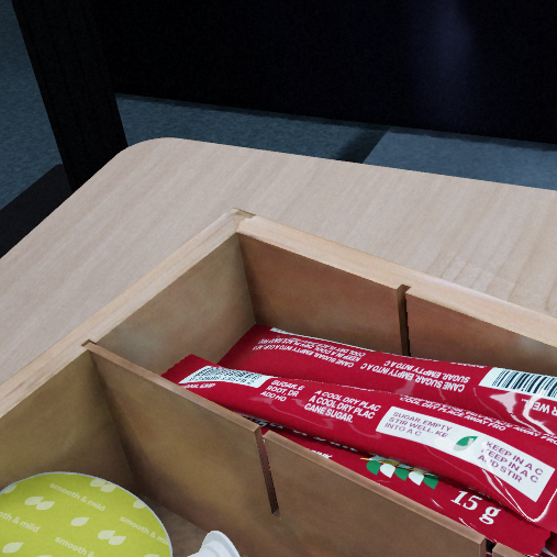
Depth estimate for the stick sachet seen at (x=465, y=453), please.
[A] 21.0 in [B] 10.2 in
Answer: [B]
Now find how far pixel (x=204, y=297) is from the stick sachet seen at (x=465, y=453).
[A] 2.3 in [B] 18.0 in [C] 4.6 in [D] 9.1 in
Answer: [C]
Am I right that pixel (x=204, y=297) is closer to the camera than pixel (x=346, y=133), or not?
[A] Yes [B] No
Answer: [A]
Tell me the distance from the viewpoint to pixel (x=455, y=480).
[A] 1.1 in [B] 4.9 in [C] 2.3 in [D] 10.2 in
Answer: [D]
